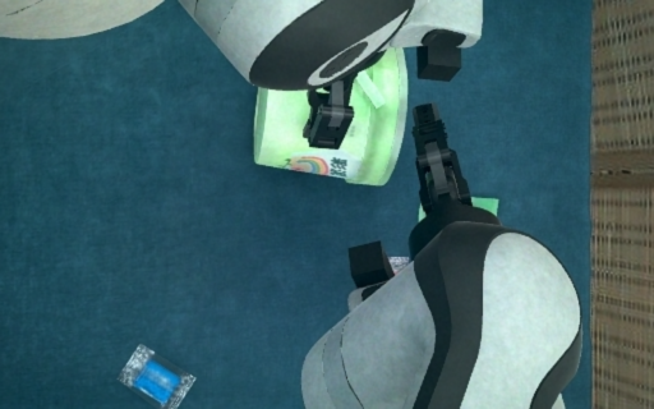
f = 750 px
I'd like to know the distance between the spot at pixel column 434, row 349 and the blue wrapped block at column 165, row 381.
Answer:
459 millimetres
Is the blue wrapped block at column 165, row 381 more remote from the camera than the spot at pixel column 309, row 28?
Answer:
Yep
the depth at the spot at pixel column 434, row 349?
Answer:
348 millimetres
